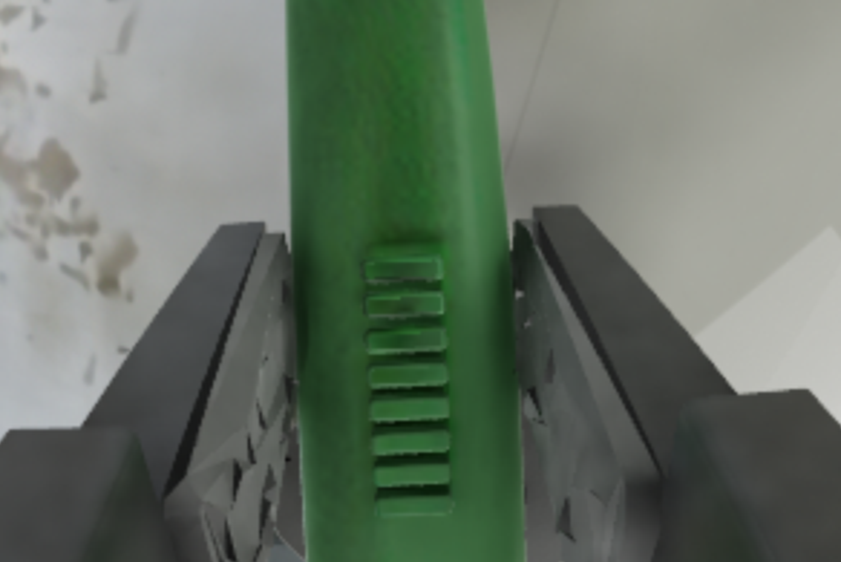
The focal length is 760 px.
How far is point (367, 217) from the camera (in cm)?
6.4
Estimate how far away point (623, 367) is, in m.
0.045
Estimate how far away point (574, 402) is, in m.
0.046
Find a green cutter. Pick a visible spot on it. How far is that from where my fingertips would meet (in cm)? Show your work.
Where the fingertips would meet: at (402, 293), depth: about 7.4 cm
Green cutter: at (390, 188), depth: about 6.4 cm
Forward = object depth - fingertip depth = 6.4 - 7.4 = -1.0 cm
Right of the fingertips: about -0.1 cm
Down from the fingertips: about -0.8 cm
Straight-line distance = sqrt(forward^2 + right^2 + down^2) = sqrt((-1.0)^2 + (-0.1)^2 + (-0.8)^2) = 1.3 cm
